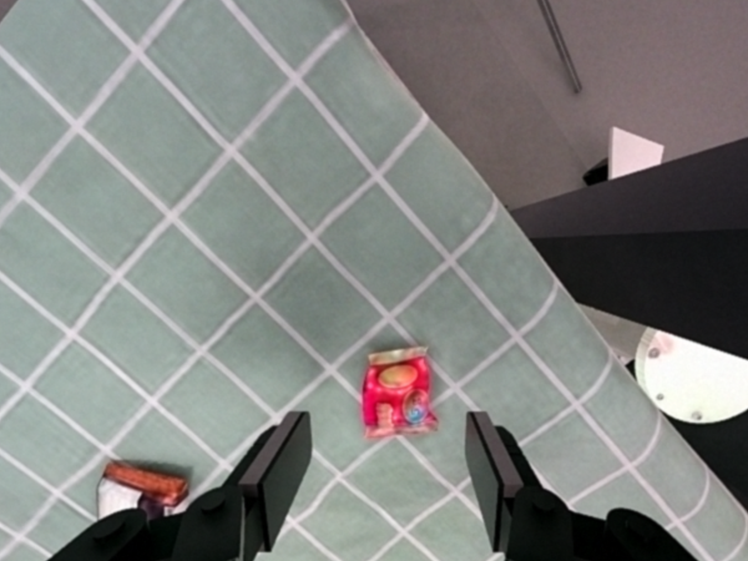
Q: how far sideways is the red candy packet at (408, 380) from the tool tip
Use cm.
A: 0.8 cm right, roughly.
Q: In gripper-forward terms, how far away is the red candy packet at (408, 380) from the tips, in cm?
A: Something like 2.4 cm.
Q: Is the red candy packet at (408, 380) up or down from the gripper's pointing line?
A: It's up in the gripper's frame.
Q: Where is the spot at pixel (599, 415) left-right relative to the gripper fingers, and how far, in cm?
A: Should be 10.3 cm right.
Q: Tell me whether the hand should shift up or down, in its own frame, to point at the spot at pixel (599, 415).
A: The gripper should go down.
